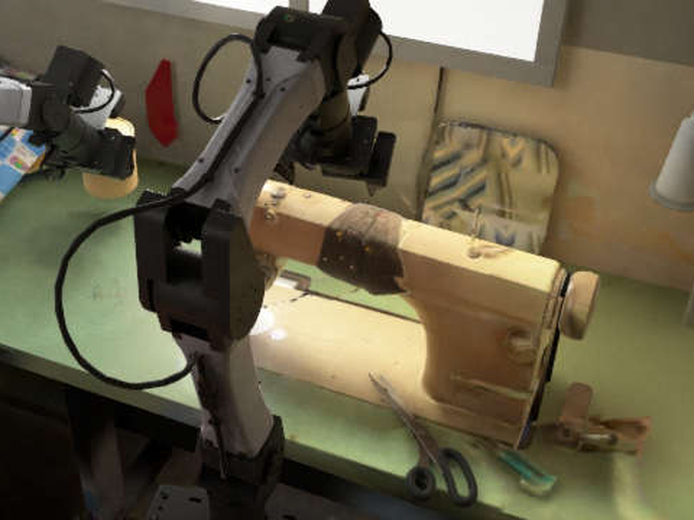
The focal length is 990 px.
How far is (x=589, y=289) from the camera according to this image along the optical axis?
1.15m

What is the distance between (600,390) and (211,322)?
67.4 centimetres

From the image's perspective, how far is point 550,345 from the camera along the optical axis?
1188mm

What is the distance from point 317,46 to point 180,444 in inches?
43.96

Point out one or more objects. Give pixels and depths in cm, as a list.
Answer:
- sewing machine handwheel (573, 301): 114.6 cm
- black handled scissors (415, 428): 123.3 cm
- sewing machine stitch dial (524, 341): 116.8 cm

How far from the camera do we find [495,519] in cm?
115.9

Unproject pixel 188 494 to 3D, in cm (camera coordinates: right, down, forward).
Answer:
(-18.2, 27.0, 113.2)

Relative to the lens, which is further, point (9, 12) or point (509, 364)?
point (9, 12)

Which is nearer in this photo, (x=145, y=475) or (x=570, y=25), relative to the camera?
(x=570, y=25)

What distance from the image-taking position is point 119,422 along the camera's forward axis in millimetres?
1851

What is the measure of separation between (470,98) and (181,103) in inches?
19.32

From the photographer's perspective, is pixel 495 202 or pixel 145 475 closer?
pixel 495 202

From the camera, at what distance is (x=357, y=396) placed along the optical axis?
1284 mm

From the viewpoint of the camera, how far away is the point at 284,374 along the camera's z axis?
1.31 metres

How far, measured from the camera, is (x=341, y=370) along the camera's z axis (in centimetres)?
132.2

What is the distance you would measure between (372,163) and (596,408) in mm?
477

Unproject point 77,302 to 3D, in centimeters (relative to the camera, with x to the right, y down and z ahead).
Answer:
(-38.4, 6.1, 139.7)

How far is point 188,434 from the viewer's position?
1791 mm
